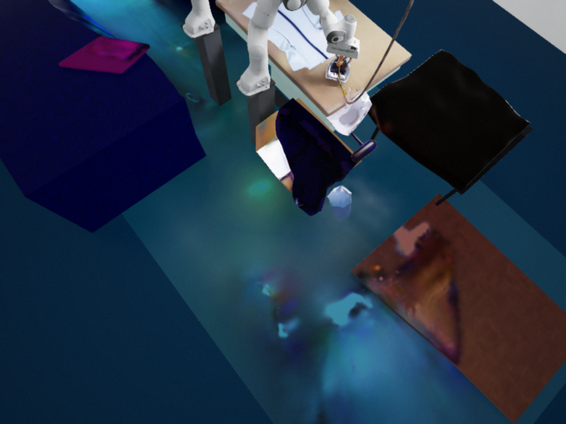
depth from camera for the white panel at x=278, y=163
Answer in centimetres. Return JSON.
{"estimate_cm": 225}

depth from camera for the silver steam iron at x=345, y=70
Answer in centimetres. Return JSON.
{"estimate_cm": 212}

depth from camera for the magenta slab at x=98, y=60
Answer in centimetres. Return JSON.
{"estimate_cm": 219}

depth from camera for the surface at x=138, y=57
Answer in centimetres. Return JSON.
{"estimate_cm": 222}

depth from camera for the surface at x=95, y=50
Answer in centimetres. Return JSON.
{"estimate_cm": 222}

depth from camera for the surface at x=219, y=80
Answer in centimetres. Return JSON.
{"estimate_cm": 275}

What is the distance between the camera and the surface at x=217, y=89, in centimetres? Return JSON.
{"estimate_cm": 282}

